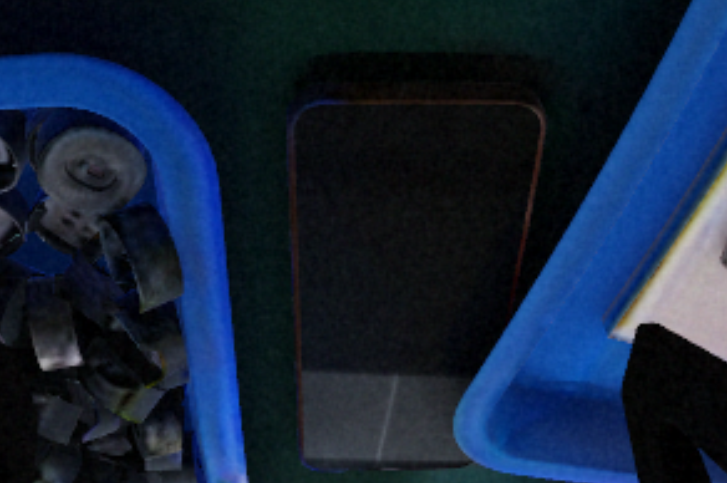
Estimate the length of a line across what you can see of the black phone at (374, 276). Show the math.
Physical span ≈ 7.0 cm
Edges: (291, 276), (520, 276)
Span in the image = 520 - 291 = 229 px
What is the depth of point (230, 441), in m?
0.269
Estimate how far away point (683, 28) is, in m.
0.171
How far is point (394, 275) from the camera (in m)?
0.245
